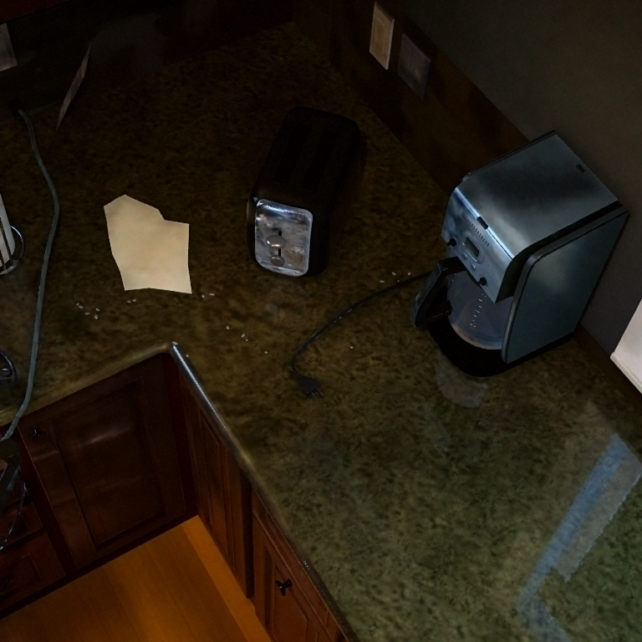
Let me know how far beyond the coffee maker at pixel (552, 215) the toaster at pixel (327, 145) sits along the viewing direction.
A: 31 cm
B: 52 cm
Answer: A
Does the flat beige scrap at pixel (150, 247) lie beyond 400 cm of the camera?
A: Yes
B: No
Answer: B
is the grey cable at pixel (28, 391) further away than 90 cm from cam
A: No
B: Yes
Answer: B
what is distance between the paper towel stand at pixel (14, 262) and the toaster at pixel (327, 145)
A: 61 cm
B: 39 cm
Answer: A
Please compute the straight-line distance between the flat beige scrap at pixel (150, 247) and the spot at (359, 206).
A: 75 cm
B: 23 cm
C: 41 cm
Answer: C
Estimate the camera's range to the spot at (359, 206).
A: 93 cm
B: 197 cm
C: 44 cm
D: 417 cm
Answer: B
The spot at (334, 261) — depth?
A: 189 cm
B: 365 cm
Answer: A
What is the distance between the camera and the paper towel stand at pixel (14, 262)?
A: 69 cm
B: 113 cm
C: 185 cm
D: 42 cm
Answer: C
